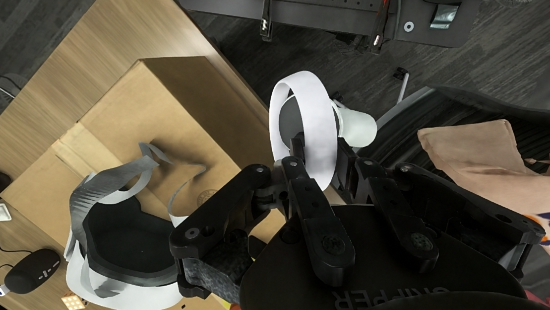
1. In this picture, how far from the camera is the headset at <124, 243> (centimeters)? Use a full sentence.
The distance between the lens and the headset at <124, 243> is 35.2 cm.
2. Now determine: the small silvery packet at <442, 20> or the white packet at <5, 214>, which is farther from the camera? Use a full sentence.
Comparing the white packet at <5, 214> and the small silvery packet at <442, 20>, the more distant object is the white packet.
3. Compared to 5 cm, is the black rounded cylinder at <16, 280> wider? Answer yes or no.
yes
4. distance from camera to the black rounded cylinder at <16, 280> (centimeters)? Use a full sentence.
The z-distance from the camera to the black rounded cylinder at <16, 280> is 65.9 cm.
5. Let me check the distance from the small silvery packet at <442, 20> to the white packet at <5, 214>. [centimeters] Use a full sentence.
The small silvery packet at <442, 20> and the white packet at <5, 214> are 129.2 cm apart.
